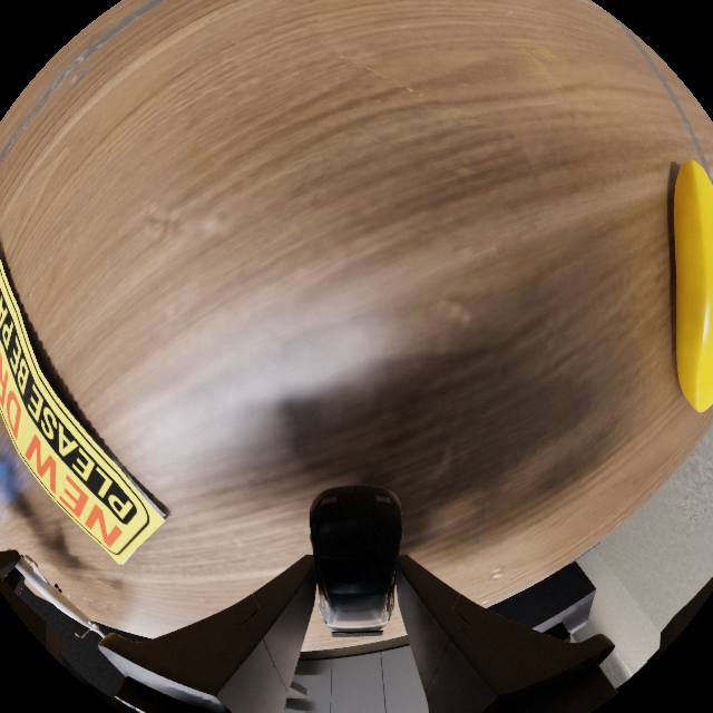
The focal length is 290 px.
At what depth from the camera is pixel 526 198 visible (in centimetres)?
8.9

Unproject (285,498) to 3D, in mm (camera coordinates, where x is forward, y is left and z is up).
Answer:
(112, 30, -60)

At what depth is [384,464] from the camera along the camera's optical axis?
0.357 ft

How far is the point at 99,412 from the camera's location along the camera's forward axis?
10.3 cm

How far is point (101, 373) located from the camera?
0.326 feet

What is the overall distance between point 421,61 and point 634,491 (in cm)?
27.7

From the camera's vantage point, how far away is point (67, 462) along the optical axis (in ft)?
0.338

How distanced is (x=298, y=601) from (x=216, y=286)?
10.4 centimetres

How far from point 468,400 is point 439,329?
30 millimetres

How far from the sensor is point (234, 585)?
12.6 cm

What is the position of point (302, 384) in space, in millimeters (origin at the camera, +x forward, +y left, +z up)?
(102, 19, -10)

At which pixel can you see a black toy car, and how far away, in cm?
[361,605], 7.2 cm

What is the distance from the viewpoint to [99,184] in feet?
0.268

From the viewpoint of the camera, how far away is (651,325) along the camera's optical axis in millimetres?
100

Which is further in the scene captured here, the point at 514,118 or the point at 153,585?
the point at 153,585

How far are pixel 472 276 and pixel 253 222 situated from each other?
0.079m

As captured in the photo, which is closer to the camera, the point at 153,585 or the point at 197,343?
the point at 197,343
